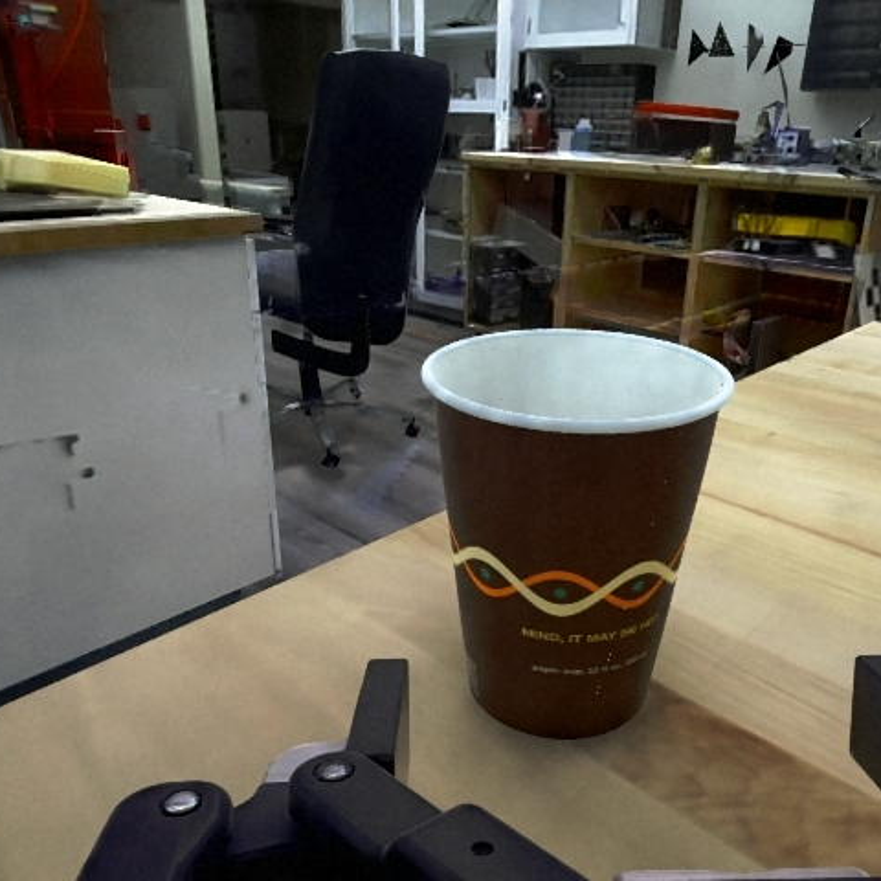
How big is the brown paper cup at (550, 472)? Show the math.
True span ≈ 12.7 cm
Edge pixels: (482, 710), (592, 330)
Span in pixels = √((592 − 482)² + (710 − 330)²) = 396 px
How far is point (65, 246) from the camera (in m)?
1.234
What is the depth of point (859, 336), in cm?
72.0
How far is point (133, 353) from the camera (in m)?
1.381
